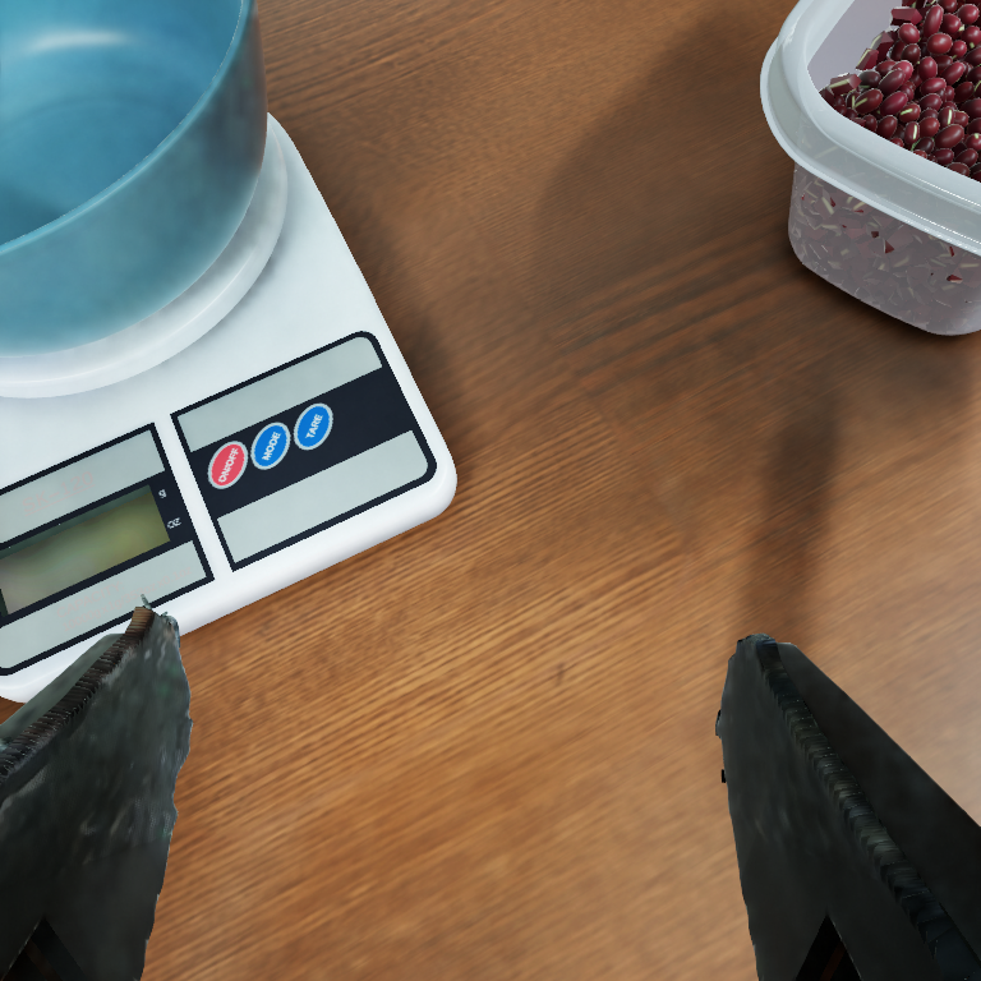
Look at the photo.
Current distance from fingertips to pixel (949, 109)? Roughly is fine. Say it as you would aloud.
eleven inches
Is pixel (747, 436) to the gripper's left or to its right?
right
how much further forward from fingertips to pixel (344, 939)
Roughly is fine. Say it as you would aloud.
two inches
Check: pixel (344, 939) lies to the left of the end effector? Reply YES or NO.
YES
